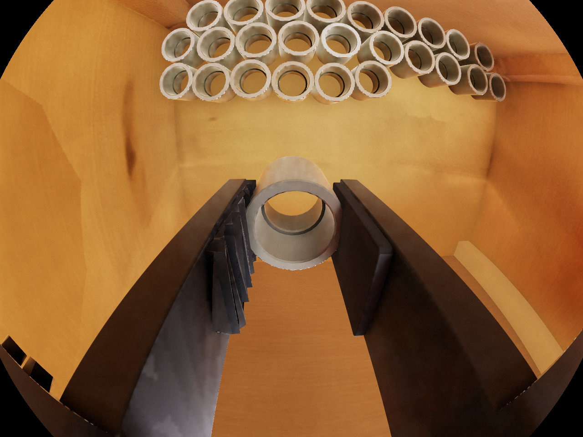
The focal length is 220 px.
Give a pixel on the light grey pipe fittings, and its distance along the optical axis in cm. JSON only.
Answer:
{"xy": [170, 86], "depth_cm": 15.1}

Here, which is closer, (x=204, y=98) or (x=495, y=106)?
(x=204, y=98)

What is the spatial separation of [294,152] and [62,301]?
21.1 centimetres

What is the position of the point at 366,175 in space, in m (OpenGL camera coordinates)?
(0.075, 0.043, -0.211)

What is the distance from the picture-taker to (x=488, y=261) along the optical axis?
0.650 feet

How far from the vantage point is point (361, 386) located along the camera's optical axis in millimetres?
119

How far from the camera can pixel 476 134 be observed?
18.5 cm

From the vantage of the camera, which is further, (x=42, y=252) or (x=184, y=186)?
(x=184, y=186)

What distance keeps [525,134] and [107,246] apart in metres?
0.390

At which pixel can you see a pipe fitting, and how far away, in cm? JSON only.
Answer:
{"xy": [293, 244], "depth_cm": 8.4}

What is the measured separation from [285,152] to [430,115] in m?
0.156

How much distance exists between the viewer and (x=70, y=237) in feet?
0.252

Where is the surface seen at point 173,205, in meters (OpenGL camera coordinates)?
(-0.115, 0.013, -0.196)

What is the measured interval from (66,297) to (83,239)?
0.035 metres

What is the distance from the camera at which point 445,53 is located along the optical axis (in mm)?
125

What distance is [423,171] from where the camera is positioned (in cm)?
20.7

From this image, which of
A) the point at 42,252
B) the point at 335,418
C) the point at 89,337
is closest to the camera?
the point at 42,252

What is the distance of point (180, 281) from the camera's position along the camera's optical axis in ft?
0.092

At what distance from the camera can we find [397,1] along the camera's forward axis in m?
0.109
